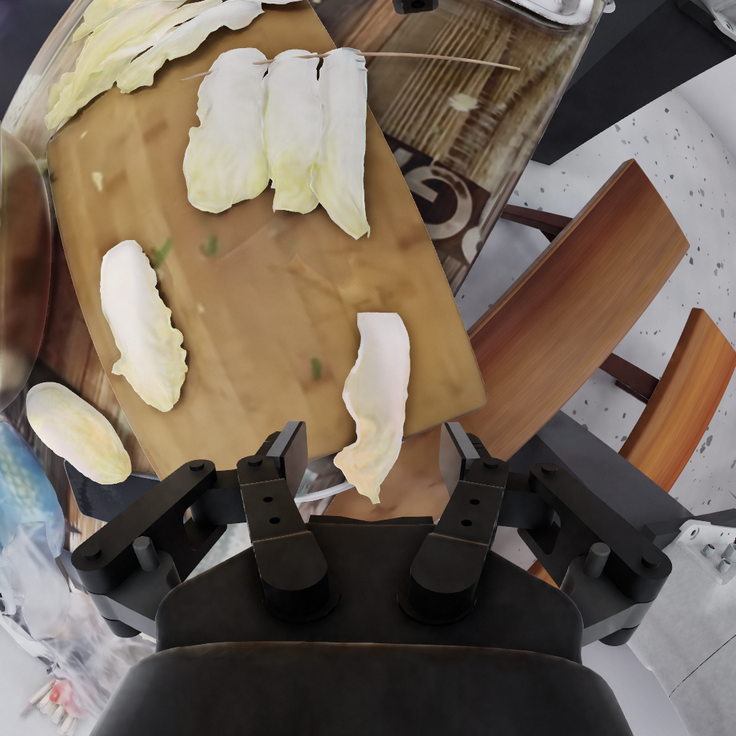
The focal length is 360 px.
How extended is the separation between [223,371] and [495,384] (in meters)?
0.42

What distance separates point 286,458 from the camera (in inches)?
4.67

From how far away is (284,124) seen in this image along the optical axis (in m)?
0.17

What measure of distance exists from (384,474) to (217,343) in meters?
0.14

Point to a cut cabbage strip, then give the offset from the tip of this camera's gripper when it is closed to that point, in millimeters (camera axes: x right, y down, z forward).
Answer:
(384, 371), offset (7, -31, 60)

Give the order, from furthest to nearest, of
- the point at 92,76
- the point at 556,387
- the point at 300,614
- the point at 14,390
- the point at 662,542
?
the point at 556,387 > the point at 662,542 > the point at 14,390 > the point at 92,76 > the point at 300,614

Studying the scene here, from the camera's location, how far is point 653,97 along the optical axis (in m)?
0.35

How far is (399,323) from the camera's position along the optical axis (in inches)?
8.28

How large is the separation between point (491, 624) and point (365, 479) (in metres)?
0.19

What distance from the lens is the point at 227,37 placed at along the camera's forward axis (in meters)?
0.17

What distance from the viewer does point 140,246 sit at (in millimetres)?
206

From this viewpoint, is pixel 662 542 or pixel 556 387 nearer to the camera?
pixel 662 542

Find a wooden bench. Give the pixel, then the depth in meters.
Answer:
[528,380], 0.522 meters

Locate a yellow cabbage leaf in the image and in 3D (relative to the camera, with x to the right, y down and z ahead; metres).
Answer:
[82, 76], at (-0.229, -0.234, 0.153)

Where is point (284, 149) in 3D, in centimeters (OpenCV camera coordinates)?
(-4.7, -12.4, 17.5)

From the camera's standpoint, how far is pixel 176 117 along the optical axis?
0.18 meters

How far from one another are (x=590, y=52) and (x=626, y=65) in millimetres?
69

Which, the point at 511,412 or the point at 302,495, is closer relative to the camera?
the point at 302,495

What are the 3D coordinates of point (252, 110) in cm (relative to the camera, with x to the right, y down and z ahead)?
(-7.0, -15.7, 17.2)

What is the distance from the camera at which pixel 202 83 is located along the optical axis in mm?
161
